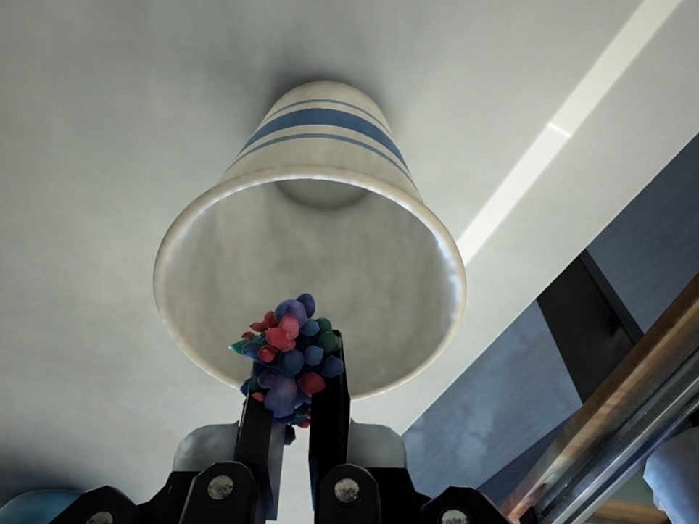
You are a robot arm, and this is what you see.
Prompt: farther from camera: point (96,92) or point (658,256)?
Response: point (658,256)

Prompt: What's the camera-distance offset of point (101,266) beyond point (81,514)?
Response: 19.3 cm

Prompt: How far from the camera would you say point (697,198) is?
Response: 124.2 cm

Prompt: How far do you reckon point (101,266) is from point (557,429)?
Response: 187.2 cm

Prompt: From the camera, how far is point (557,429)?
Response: 181.1 cm

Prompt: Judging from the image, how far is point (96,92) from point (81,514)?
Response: 19.1 cm

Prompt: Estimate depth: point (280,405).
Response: 10.4 cm

